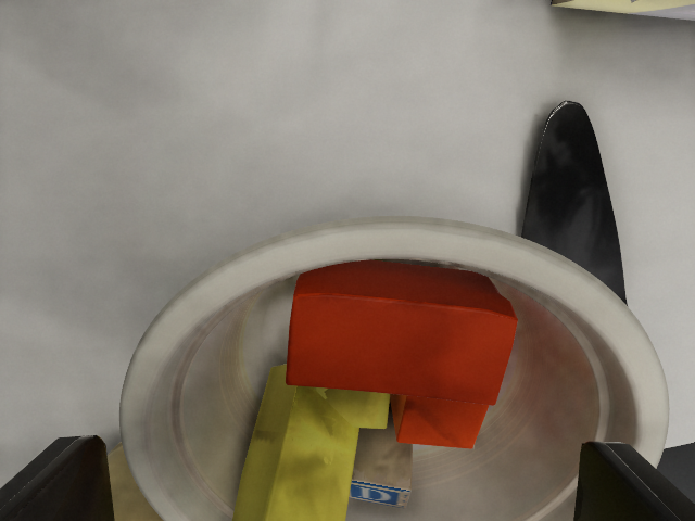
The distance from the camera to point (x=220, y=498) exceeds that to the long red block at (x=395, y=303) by 1.5 in.
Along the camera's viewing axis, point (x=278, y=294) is 6.2 in out.
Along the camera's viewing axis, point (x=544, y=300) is 3.9 in out.
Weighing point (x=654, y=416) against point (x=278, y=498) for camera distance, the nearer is point (x=654, y=416).
